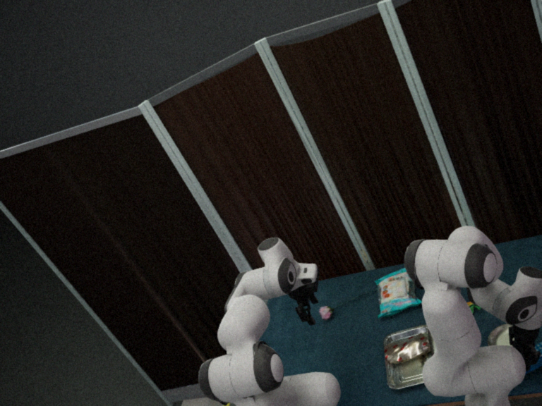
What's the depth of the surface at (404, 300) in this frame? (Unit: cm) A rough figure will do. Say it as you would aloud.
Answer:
two hundred forty-two centimetres
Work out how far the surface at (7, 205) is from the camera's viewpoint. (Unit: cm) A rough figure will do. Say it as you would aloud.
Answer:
two hundred ninety-one centimetres
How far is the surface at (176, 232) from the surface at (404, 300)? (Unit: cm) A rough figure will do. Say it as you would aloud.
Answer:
ninety-seven centimetres
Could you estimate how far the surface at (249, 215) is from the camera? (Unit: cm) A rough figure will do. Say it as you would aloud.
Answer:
two hundred sixty-five centimetres
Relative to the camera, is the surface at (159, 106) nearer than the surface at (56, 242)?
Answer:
yes
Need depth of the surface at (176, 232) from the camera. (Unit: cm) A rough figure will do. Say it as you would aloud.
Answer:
two hundred seventy-two centimetres
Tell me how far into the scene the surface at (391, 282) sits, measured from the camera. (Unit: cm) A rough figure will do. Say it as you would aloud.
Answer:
two hundred fifty-one centimetres
